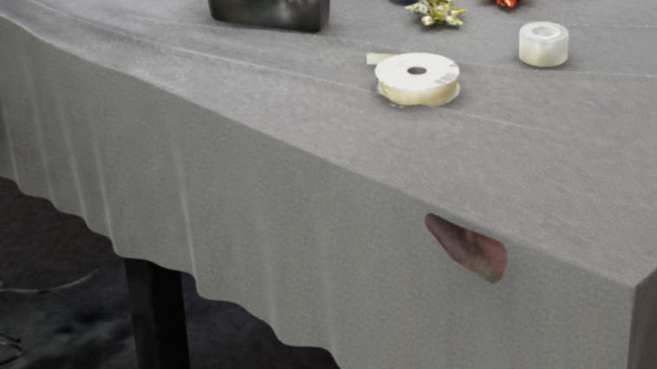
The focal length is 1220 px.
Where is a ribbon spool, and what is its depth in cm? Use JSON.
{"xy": [402, 87], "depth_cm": 115.2}
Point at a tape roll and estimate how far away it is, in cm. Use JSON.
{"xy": [547, 46], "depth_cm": 123.1}
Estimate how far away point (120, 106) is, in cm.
125.6
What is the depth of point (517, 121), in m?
1.137
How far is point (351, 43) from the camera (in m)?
1.282
